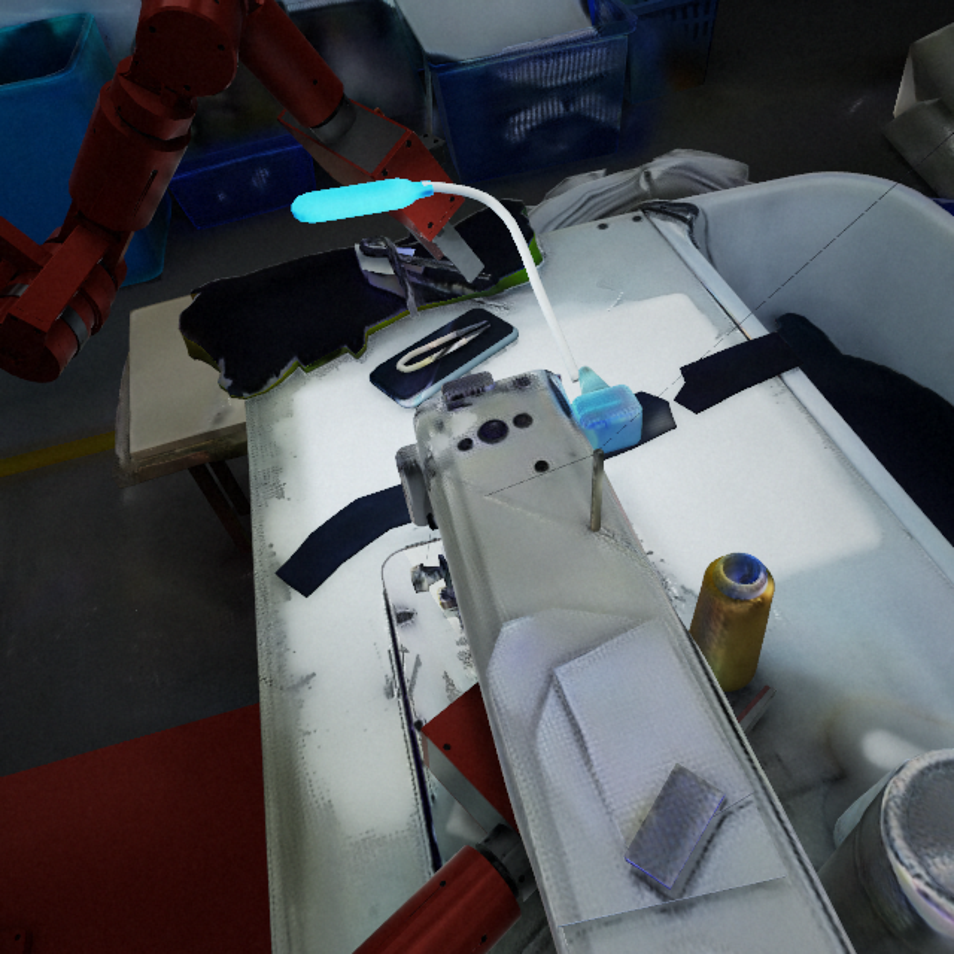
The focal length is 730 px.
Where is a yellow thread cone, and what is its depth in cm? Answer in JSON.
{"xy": [732, 619], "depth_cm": 43.2}
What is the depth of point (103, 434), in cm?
182.9
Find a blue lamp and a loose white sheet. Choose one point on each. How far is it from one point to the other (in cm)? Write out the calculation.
Blue lamp: pixel (611, 409), depth ≈ 39.7 cm
Loose white sheet: pixel (643, 704), depth ≈ 27.6 cm
Gap across the image ≈ 12.2 cm
Depth gap = 39.7 - 27.6 = 12.1 cm
Total distance = sqrt(gap across the image^2 + depth gap^2) = sqrt(12.2^2 + 12.1^2) = 17.2 cm
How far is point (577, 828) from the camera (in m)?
0.25
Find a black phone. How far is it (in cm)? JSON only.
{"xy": [471, 354], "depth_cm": 75.0}
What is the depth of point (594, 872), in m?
0.24
